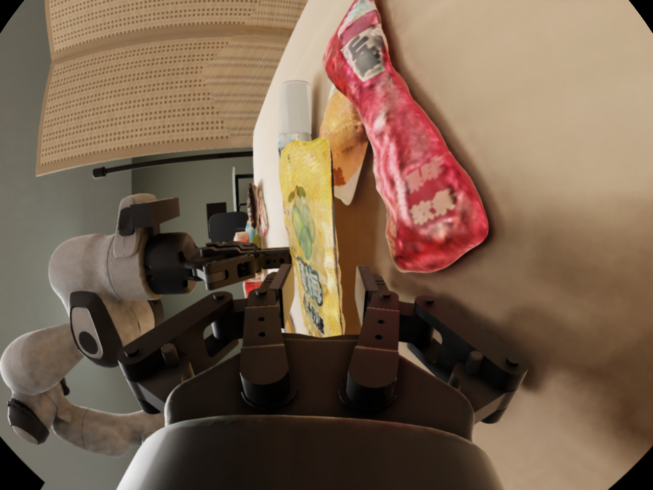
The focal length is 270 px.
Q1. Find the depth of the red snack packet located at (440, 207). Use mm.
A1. That's 99 mm.

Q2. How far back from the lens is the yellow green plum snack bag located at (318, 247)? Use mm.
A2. About 181 mm.

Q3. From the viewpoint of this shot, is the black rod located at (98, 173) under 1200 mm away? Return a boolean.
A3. True

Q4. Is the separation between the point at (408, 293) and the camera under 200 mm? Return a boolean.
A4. True

